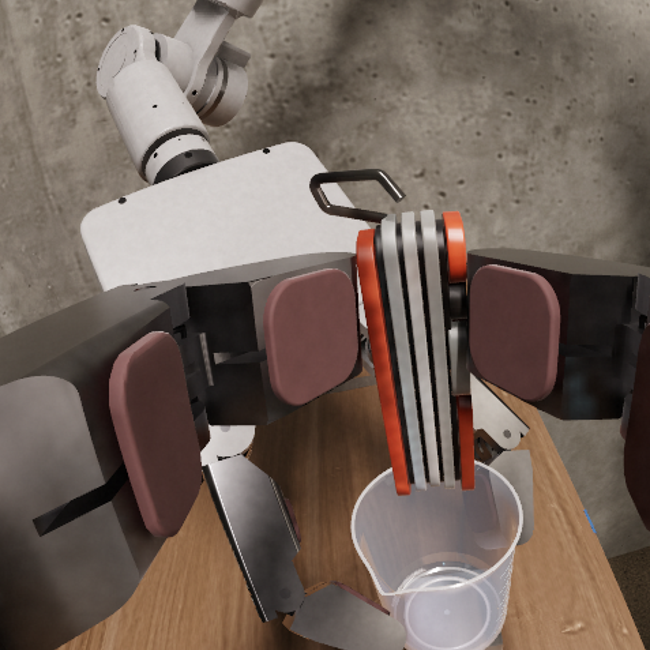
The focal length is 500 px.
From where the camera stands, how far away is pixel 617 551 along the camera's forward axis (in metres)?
1.10

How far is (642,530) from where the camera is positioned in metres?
1.06

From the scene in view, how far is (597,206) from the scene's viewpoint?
661mm

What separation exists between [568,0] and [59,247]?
80.1 cm

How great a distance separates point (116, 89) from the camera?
0.32 m

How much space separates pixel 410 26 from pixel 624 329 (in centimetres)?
60.3

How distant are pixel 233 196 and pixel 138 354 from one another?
238 millimetres

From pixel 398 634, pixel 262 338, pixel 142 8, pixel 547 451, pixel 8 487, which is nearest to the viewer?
pixel 8 487

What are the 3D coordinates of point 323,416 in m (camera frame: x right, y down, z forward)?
(-0.002, 0.093, 0.508)

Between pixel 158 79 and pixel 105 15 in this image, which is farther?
pixel 105 15

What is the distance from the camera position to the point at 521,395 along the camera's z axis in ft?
0.36

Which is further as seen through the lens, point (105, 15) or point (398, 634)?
point (105, 15)

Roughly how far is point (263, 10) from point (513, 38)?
1.045 feet

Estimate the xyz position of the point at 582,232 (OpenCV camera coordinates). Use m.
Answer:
(0.383, -0.149, 0.683)

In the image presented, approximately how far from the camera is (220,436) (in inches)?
8.92

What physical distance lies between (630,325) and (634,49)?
27.40 inches

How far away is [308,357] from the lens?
0.12 m

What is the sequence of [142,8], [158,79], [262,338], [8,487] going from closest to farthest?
1. [8,487]
2. [262,338]
3. [158,79]
4. [142,8]

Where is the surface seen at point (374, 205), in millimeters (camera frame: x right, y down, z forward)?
(64, -165, 678)

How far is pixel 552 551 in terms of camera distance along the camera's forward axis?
311mm

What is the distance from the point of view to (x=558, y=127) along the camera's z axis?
1.999ft

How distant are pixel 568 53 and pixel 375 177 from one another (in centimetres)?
61.7
